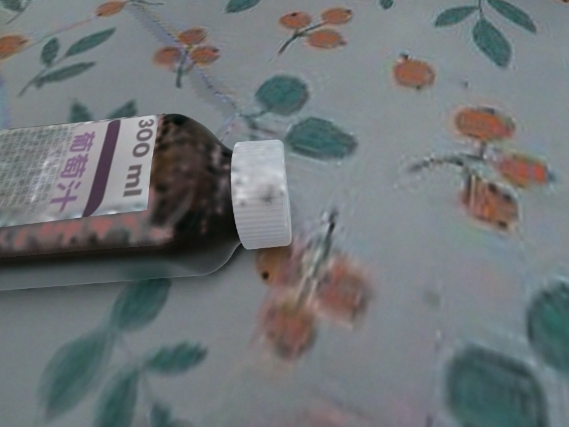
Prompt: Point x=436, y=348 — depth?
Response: 9.1 centimeters

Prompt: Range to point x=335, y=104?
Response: 13.7 centimeters

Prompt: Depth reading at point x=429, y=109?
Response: 13.2 centimeters

